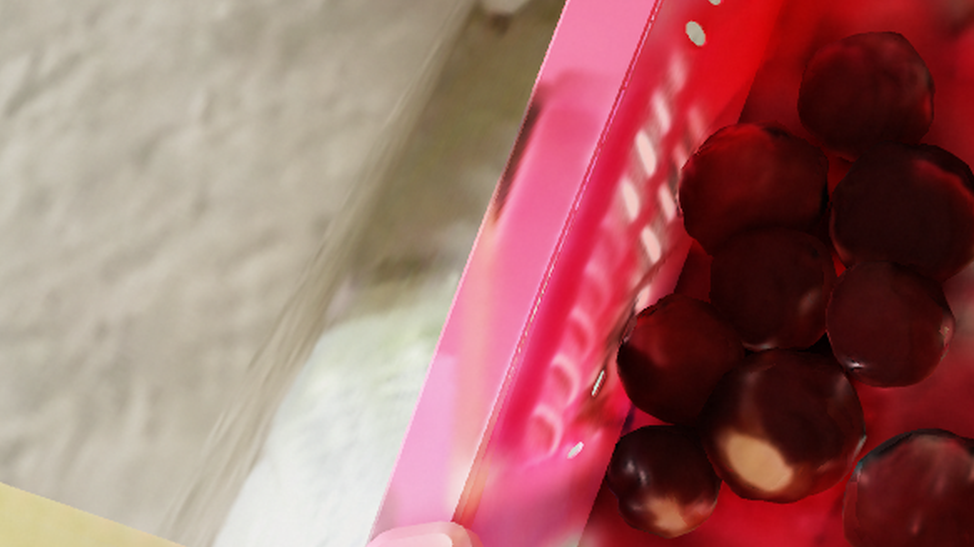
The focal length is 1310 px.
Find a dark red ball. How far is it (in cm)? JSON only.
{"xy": [794, 292], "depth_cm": 46.6}
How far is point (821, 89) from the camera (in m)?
0.495
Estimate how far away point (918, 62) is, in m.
0.496
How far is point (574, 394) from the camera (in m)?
0.470
